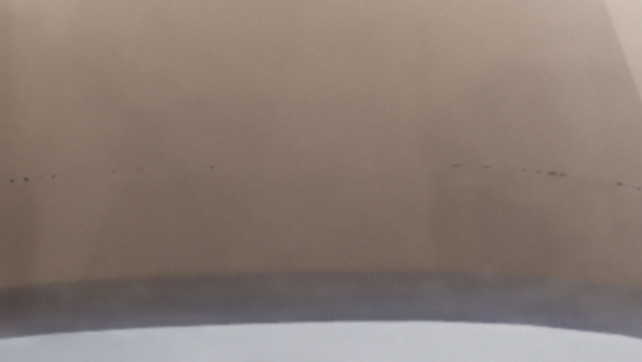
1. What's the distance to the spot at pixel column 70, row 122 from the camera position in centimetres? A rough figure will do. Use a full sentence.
The distance between the lens and the spot at pixel column 70, row 122 is 7cm.
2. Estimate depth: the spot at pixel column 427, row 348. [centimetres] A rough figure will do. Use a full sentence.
The spot at pixel column 427, row 348 appears at a camera distance of 6cm.
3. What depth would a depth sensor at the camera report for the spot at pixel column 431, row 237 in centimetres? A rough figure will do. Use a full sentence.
From the look of it, the spot at pixel column 431, row 237 is 6cm from the camera.
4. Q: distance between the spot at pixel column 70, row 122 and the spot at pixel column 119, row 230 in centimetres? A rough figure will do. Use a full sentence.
The real-world distance between the spot at pixel column 70, row 122 and the spot at pixel column 119, row 230 is approximately 1cm.
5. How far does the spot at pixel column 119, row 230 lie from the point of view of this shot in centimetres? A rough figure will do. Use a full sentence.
The spot at pixel column 119, row 230 appears at a camera distance of 7cm.
